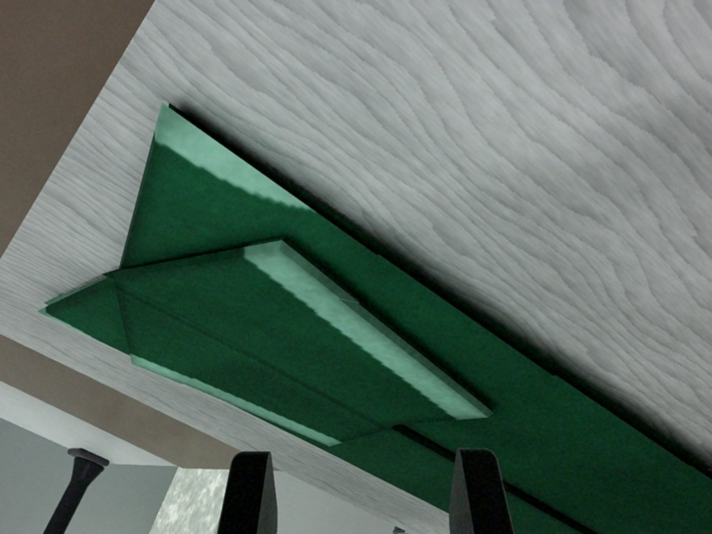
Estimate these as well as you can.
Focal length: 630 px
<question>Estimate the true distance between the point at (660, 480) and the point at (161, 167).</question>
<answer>19.4cm</answer>
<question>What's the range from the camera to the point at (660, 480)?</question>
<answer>It's 22.1cm away.</answer>
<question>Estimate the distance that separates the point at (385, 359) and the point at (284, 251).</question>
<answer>Just about 5.5cm.</answer>
